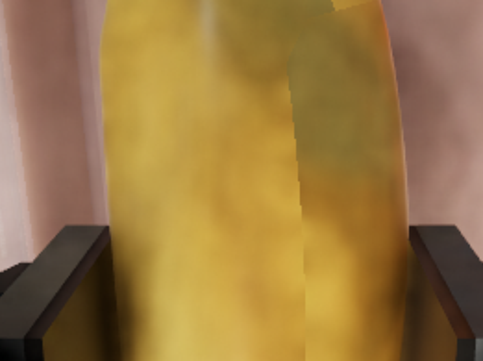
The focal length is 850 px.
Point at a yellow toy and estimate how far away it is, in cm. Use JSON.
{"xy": [224, 250], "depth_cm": 8.4}
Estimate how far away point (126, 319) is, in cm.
9.6
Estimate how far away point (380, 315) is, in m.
0.093
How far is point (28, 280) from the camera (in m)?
0.084
